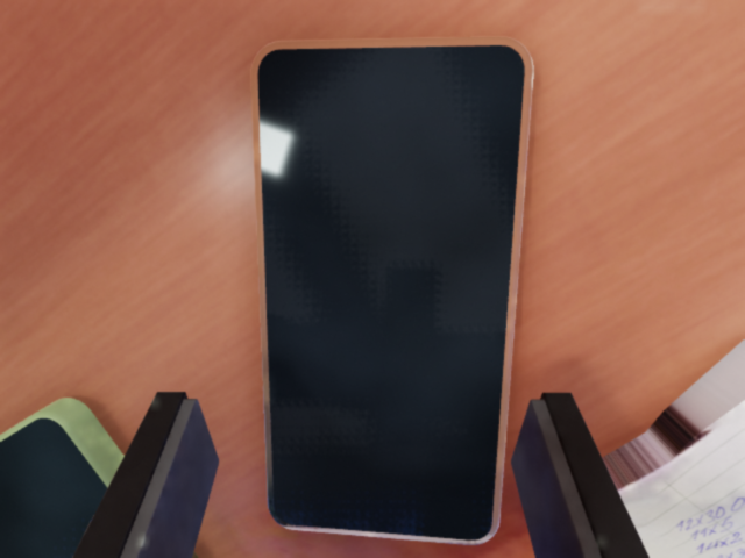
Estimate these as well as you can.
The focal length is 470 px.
Width of the phone located at [355, 423] please.
(a) 7.4 centimetres (b) 12.0 centimetres (c) 4.6 centimetres
a

At what distance from the camera does the phone located at [355, 423] appear?
(a) 14.3 centimetres (b) 31.3 centimetres
a

What is the maximum extent of the phone located at [355, 423]?
(a) 5.5 centimetres (b) 14.8 centimetres (c) 24.3 centimetres (d) 9.0 centimetres
b

